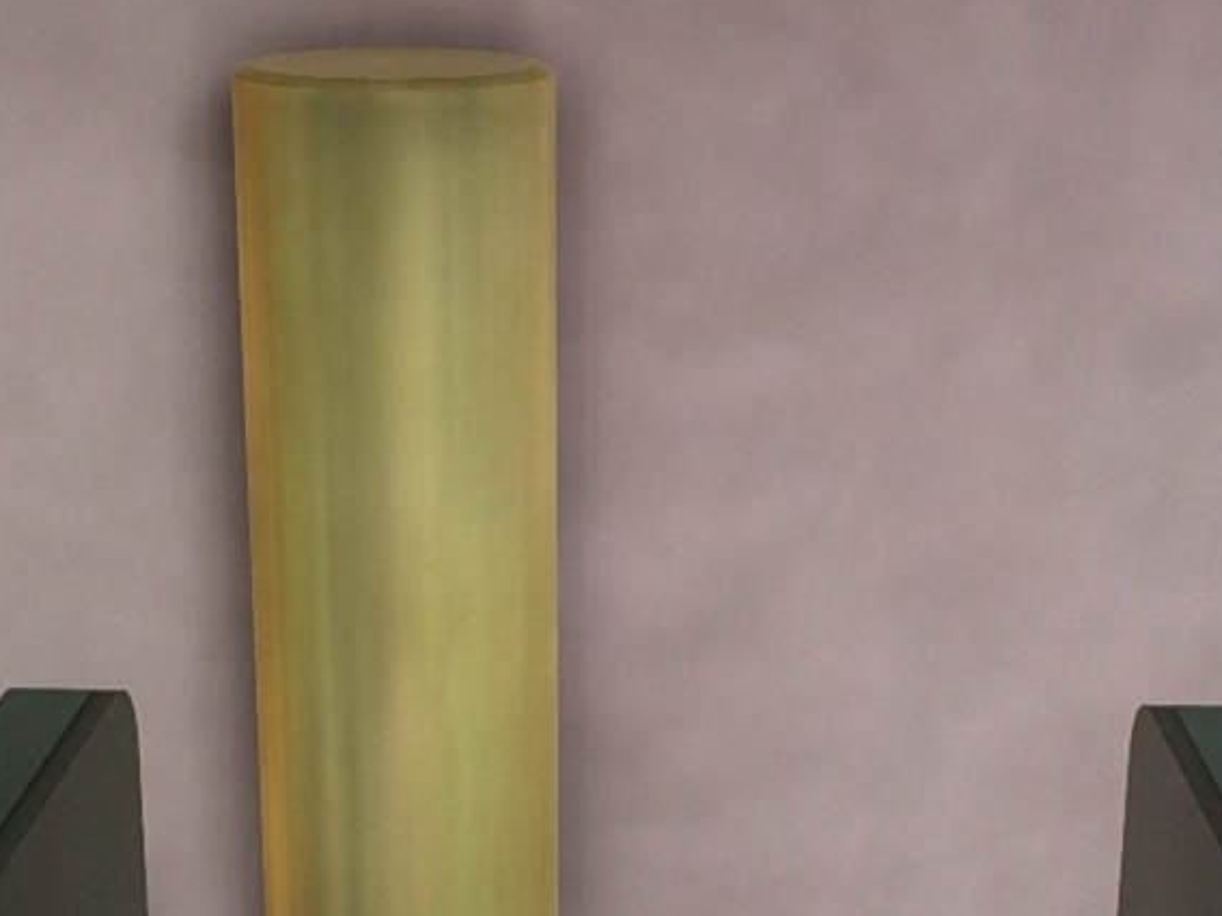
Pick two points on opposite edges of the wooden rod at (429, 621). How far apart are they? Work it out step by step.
True span ≈ 2.5 cm
Edges: (254, 622), (555, 621)
Span in pixels = √((555 - 254)² + (622 - 621)²) = 301 px
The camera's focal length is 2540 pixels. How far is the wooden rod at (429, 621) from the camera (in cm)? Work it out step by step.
Distance = focal length × true span / span in pixels = 2540 × 2.5 / 301 = 21.1 cm
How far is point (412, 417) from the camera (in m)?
0.197
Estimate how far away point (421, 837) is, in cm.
20.7
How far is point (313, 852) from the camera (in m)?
0.210
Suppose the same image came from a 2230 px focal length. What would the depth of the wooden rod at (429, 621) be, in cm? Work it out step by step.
Distance = focal length × true span / span in pixels = 2230 × 2.5 / 301 = 18.5 cm
